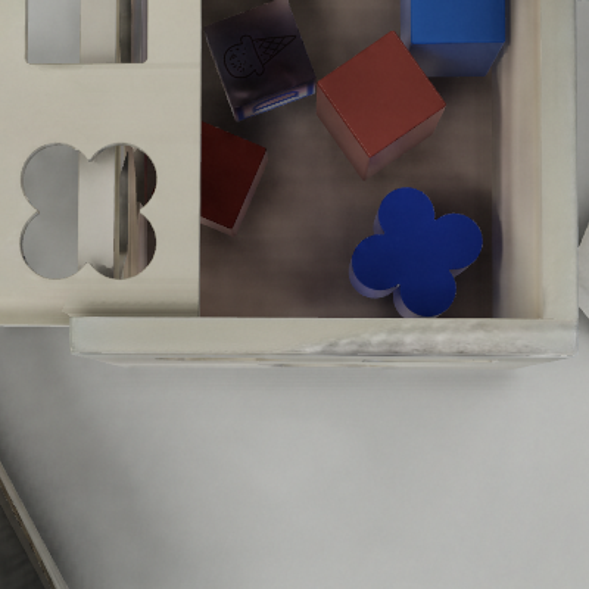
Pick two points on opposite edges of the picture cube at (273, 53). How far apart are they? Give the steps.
True span ≈ 3.0 cm
Edge pixels: (218, 74), (303, 43)
Span in pixels = √((303 − 218)² + (74 − 43)²) = 90 px
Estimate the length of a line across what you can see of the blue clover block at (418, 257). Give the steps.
True span ≈ 2.9 cm
Edge pixels: (374, 233), (453, 277)
Span in pixels = √((453 − 374)² + (277 − 233)²) = 90 px
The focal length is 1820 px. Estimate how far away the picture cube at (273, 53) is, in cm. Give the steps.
Distance = focal length × true span / span in pixels = 1820 × 3.0 / 90 = 60.7 cm
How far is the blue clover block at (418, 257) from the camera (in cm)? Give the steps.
Distance = focal length × true span / span in pixels = 1820 × 2.9 / 90 = 58.6 cm
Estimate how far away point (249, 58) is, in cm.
60.4
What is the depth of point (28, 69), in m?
0.52
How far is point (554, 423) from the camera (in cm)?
63.3
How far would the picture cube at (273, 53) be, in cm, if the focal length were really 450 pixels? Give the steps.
Distance = focal length × true span / span in pixels = 450 × 3.0 / 90 = 15.0 cm
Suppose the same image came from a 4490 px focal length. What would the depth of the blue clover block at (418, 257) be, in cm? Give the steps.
Distance = focal length × true span / span in pixels = 4490 × 2.9 / 90 = 144.7 cm
